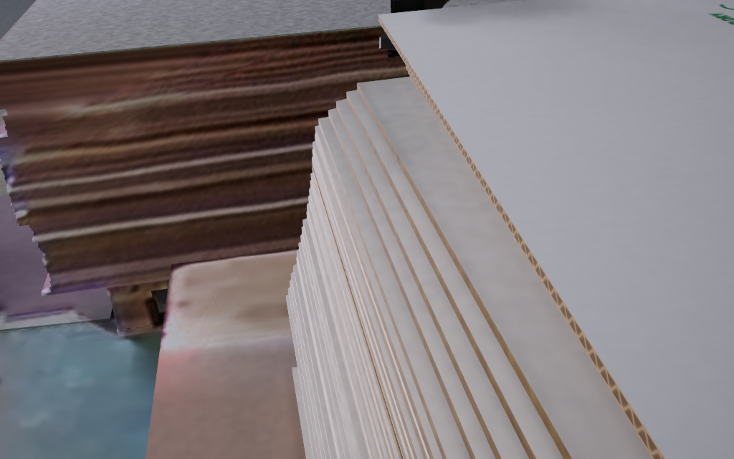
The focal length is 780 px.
more distant of pixel 728,196 / pixel 211,152: Pixel 211,152
pixel 632,157 depth from viewpoint: 30cm
pixel 725,343 camera range: 20cm
pixel 437,383 depth estimate: 25cm
nearer to lens (pixel 695,143 / pixel 133,338): Pixel 695,143
